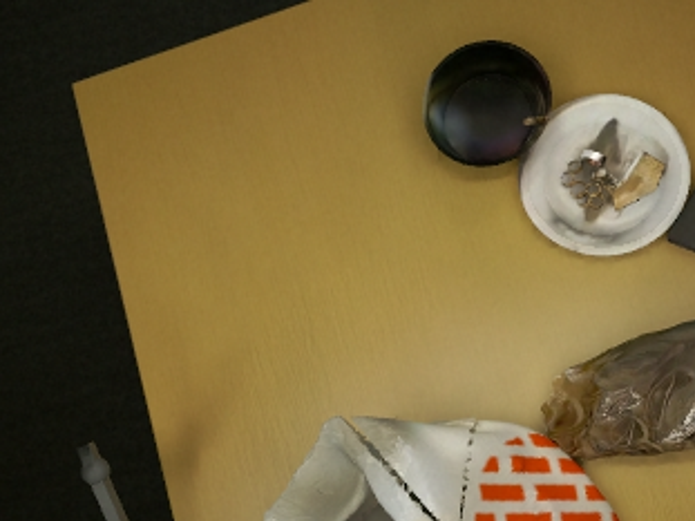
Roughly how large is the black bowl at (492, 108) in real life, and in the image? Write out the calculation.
Actual size: about 17.8 cm
Opposite edges: (422, 103), (551, 103)
Size in the image = 551 - 422 = 129 px
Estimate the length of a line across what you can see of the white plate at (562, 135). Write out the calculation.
Actual size: about 23.1 cm
Opposite edges: (558, 245), (653, 107)
Size in the image = sqrt((653 - 558)^2 + (245 - 107)^2) = 168 px
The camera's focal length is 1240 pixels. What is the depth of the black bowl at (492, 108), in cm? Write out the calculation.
Depth = focal length * actual size / size in the image = 1240 * 17.8 / 129 = 171.1 cm
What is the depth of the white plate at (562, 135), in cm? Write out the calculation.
Depth = focal length * actual size / size in the image = 1240 * 23.1 / 168 = 170.5 cm
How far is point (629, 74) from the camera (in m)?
1.731
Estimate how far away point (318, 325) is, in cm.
173.7
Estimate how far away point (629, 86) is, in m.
1.728
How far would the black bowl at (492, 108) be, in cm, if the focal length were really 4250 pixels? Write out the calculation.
Depth = focal length * actual size / size in the image = 4250 * 17.8 / 129 = 586.4 cm
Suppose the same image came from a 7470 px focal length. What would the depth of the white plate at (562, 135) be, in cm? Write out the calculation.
Depth = focal length * actual size / size in the image = 7470 * 23.1 / 168 = 1027.1 cm
